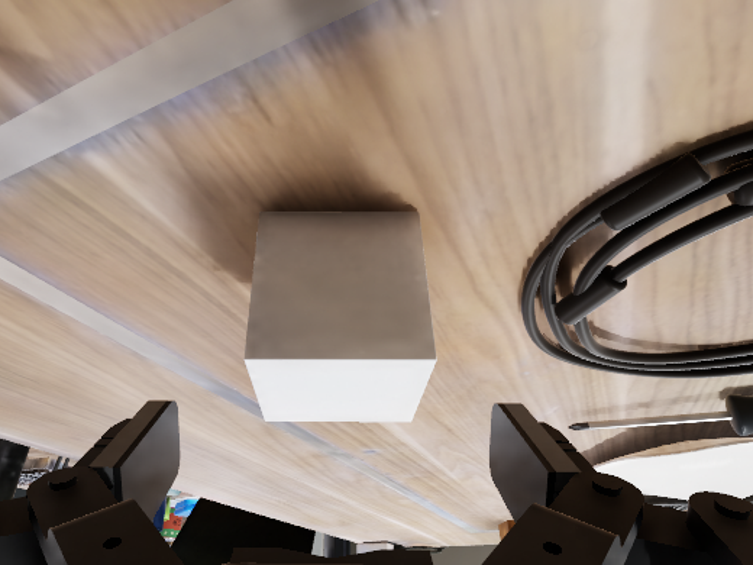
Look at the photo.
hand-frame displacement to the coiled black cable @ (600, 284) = 11.1 cm to the right; 2.7 cm up; 7.6 cm forward
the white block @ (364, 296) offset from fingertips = 1.0 cm to the right; 2.9 cm up; 4.2 cm forward
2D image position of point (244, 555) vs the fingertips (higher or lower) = lower
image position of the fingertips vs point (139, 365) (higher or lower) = lower
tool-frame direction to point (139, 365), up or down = down
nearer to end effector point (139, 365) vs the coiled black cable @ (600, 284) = the coiled black cable @ (600, 284)
